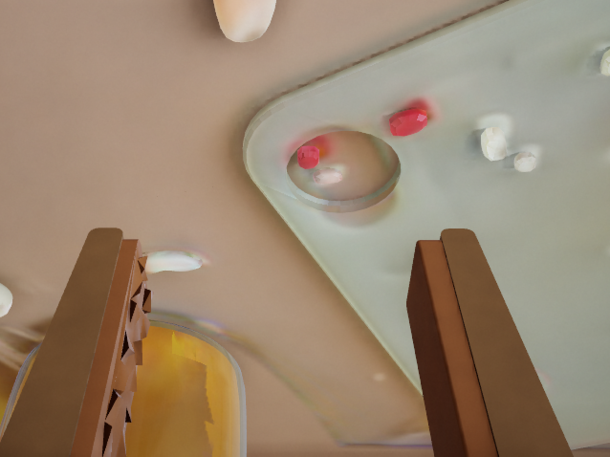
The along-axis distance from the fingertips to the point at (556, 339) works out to 4.1 inches.
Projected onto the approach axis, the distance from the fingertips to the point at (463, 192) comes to 3.6 inches.
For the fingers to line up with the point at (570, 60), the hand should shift 2.7 inches right.
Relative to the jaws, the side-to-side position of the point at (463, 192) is 2.0 inches right.
